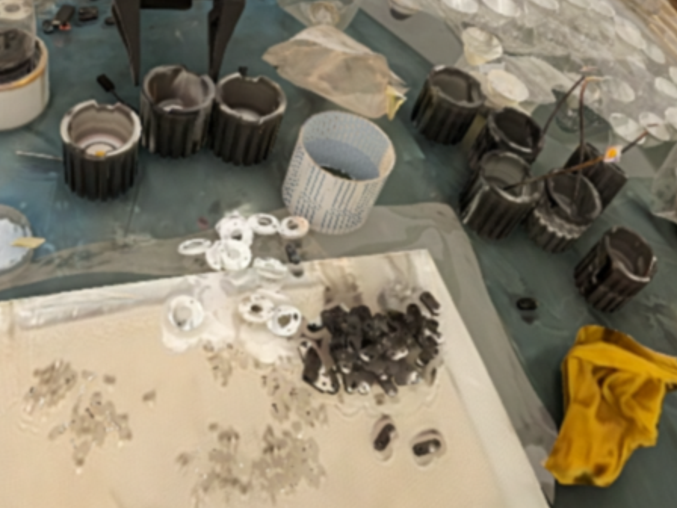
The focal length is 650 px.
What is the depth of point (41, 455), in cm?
35.9
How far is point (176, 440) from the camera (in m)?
0.384
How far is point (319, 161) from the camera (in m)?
0.570
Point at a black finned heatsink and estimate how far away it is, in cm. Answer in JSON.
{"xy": [191, 99], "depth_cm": 55.1}
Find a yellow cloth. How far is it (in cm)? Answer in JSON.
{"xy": [636, 380], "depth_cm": 43.4}
